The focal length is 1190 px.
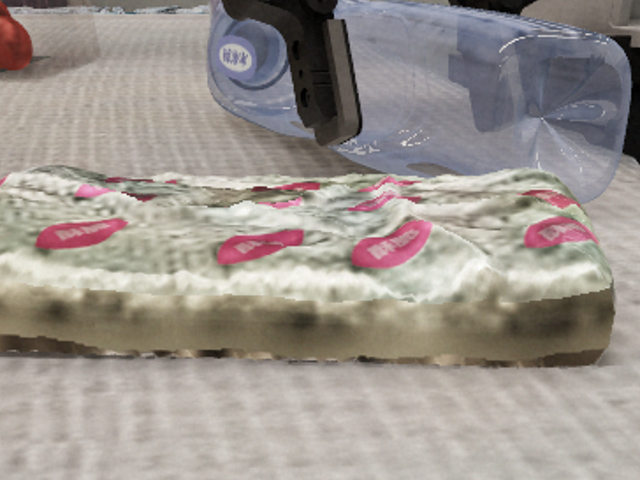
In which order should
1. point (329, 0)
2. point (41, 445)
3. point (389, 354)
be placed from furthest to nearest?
point (329, 0) > point (389, 354) > point (41, 445)

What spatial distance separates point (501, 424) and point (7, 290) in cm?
10.4

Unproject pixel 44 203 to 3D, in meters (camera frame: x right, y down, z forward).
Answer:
(-0.063, -0.008, 0.271)

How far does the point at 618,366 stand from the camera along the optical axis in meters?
0.239

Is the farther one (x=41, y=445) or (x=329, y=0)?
(x=329, y=0)

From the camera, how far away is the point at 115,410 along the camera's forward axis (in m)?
0.219

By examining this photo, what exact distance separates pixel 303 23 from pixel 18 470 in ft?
0.732

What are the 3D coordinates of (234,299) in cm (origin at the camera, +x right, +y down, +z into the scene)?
(-1.7, 1.2, 24.2)

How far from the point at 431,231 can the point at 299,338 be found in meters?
0.037

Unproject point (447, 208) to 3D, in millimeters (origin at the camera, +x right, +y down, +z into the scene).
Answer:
(29, -7, 271)

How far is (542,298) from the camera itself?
23.8 cm

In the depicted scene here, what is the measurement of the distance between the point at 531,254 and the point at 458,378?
3.2 centimetres

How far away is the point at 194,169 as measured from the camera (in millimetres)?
422

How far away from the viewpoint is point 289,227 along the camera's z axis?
0.264 meters

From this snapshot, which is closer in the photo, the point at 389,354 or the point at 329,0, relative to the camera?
the point at 389,354

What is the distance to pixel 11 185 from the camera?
0.941ft

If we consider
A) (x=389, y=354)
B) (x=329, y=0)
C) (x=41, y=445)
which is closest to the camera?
(x=41, y=445)

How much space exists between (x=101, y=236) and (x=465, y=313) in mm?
80

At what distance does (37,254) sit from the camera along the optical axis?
25.0cm

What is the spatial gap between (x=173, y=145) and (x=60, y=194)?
0.186m

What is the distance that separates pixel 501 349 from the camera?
0.778 ft

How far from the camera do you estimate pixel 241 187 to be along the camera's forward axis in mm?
316
